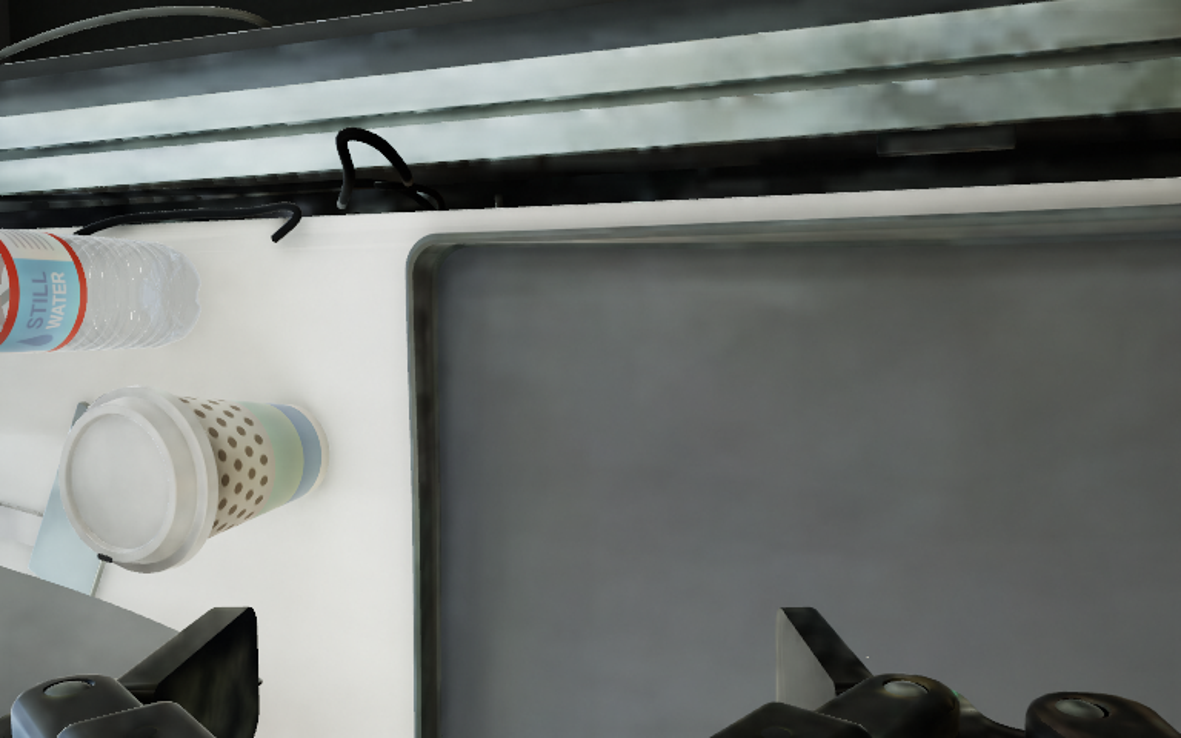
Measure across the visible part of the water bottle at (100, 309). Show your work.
Actual size ~ 6.4 cm
Edges: (100, 236), (100, 350)
Apparent size = 350 - 236 = 114 px
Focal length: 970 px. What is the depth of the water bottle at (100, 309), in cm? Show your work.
Depth = focal length * actual size / apparent size = 970 * 6.4 / 114 = 54.5 cm
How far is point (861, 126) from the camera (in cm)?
58.4
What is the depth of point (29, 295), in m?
0.487
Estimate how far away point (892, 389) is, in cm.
45.4
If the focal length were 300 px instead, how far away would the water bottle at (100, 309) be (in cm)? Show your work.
Depth = focal length * actual size / apparent size = 300 * 6.4 / 114 = 16.8 cm
